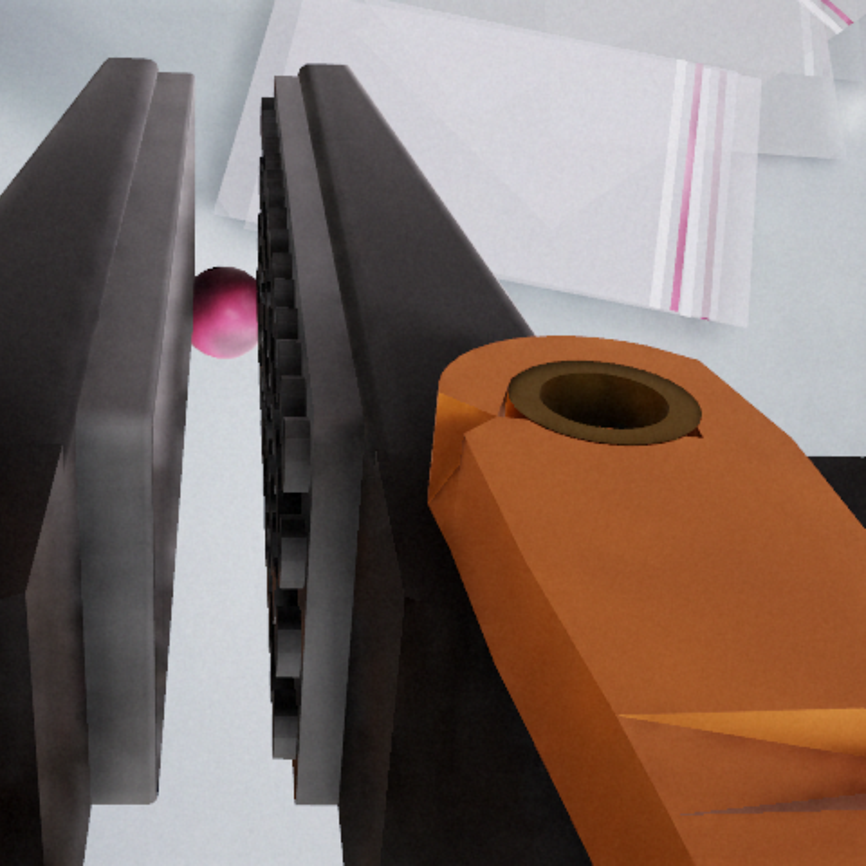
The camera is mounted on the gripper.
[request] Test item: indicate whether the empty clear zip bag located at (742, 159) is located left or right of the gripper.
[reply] right
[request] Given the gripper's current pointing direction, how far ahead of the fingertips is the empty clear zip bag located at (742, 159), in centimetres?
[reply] 17.8
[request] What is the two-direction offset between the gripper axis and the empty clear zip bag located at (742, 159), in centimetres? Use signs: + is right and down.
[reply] 11.3, 4.8
